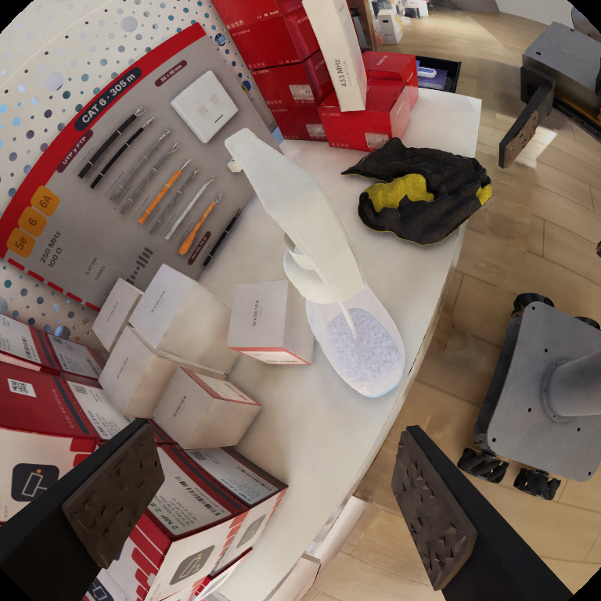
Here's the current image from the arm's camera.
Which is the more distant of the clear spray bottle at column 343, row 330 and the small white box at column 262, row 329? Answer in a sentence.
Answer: The small white box lies farther out.
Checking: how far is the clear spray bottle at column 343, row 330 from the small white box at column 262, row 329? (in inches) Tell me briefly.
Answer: Approximately 4.7 inches.
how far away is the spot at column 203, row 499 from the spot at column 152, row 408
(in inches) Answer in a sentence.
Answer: My estimate is 4.8 inches.
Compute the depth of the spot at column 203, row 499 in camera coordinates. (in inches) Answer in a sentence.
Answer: The camera is 6.5 inches from the spot at column 203, row 499.
